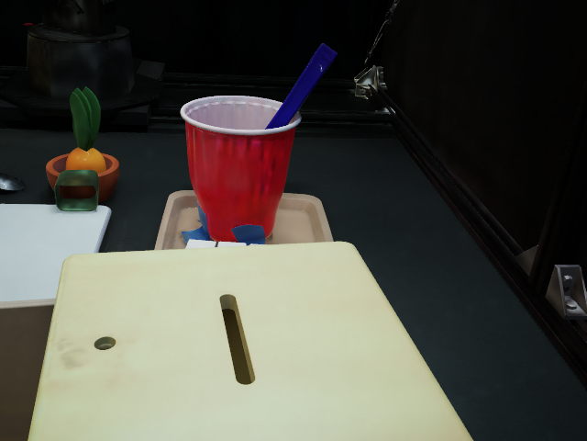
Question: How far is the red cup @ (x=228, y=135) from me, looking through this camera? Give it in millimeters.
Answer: 475 mm

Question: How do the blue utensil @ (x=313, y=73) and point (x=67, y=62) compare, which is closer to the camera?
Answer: the blue utensil @ (x=313, y=73)

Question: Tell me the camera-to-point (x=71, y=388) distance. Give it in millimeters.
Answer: 226 mm

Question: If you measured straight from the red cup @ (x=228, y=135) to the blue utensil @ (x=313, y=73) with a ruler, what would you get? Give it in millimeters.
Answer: 83 mm

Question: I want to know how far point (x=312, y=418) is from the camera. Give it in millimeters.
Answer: 221 mm

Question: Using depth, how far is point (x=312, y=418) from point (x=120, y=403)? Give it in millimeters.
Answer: 68 mm

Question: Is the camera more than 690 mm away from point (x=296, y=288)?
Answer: nope

